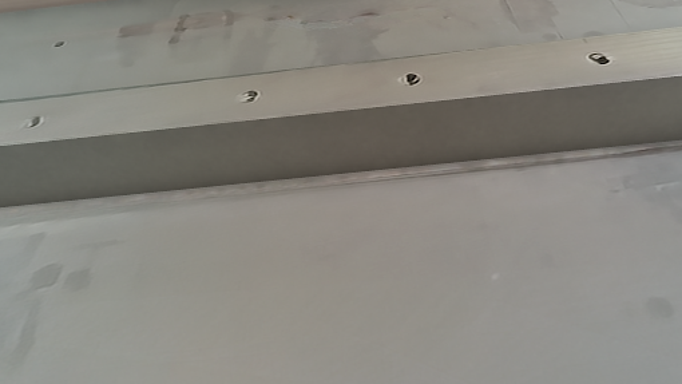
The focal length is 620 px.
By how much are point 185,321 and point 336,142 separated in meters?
0.102

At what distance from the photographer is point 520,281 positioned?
9.24 inches

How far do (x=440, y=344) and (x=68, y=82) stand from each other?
0.844 feet

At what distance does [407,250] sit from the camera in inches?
9.96

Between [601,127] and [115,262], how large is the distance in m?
0.224

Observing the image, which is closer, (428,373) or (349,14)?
(428,373)

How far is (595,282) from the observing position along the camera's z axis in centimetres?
23.0

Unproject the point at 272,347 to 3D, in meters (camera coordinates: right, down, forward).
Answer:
(-0.025, 0.057, 0.226)

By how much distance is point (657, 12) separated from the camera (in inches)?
13.21

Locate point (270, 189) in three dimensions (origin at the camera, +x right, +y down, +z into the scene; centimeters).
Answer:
(-3.3, -0.1, 29.1)

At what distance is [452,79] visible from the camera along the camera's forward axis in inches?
10.86

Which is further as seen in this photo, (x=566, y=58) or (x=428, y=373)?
(x=566, y=58)

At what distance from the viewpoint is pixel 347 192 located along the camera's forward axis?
28.4 centimetres

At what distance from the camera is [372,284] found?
242 millimetres

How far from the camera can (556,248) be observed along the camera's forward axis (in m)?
0.245

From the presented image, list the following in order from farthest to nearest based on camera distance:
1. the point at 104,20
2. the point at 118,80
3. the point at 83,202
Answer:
1. the point at 104,20
2. the point at 118,80
3. the point at 83,202

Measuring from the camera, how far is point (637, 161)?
27.6 cm

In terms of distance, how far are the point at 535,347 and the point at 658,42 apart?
15.9cm

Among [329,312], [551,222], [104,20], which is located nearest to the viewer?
[329,312]

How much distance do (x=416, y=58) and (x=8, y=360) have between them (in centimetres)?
21.4

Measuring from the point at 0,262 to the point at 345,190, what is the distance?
0.512ft

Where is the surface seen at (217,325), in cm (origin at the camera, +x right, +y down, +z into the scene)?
(-4.7, 5.2, 23.6)

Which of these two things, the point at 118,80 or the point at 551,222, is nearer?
the point at 551,222
